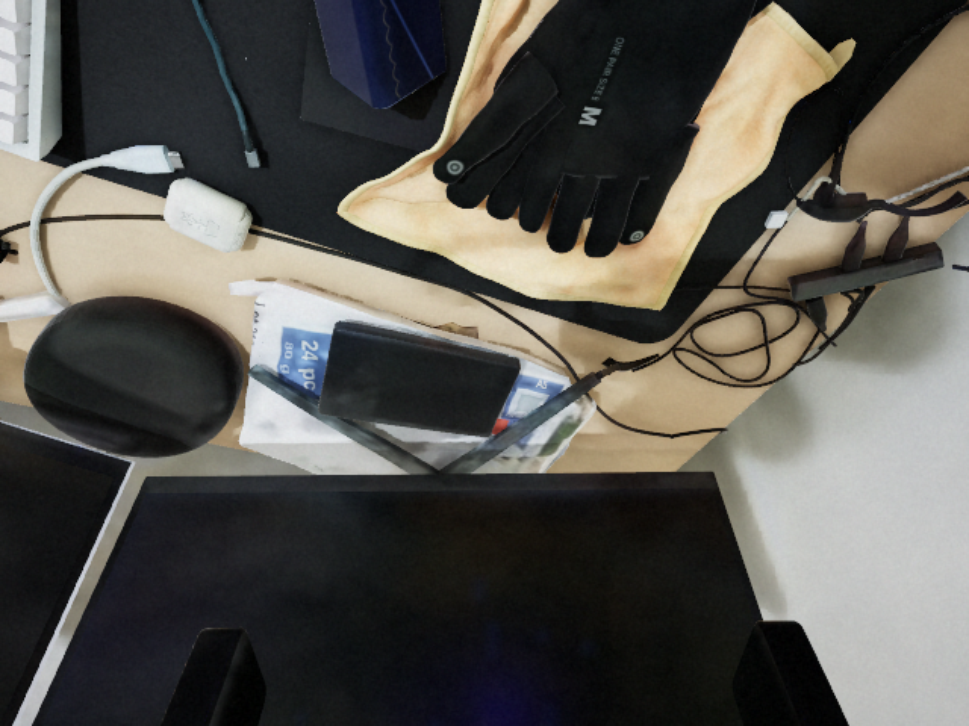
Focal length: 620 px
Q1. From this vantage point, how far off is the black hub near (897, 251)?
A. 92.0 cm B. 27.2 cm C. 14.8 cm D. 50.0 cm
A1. D

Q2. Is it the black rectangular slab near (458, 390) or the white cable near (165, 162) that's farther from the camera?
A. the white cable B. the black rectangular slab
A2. B

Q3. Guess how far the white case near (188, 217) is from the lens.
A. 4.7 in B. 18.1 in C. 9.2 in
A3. B

